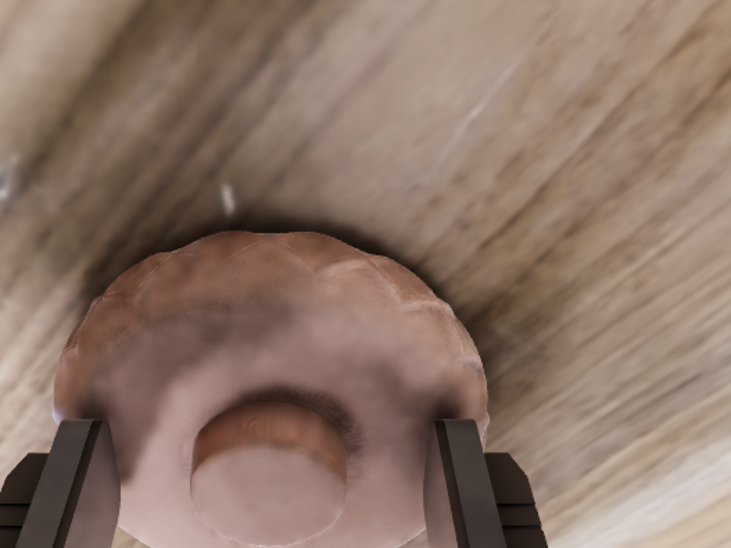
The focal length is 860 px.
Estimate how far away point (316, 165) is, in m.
0.135
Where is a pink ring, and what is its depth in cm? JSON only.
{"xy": [269, 341], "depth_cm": 13.3}
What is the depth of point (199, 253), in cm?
13.4
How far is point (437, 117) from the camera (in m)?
0.130
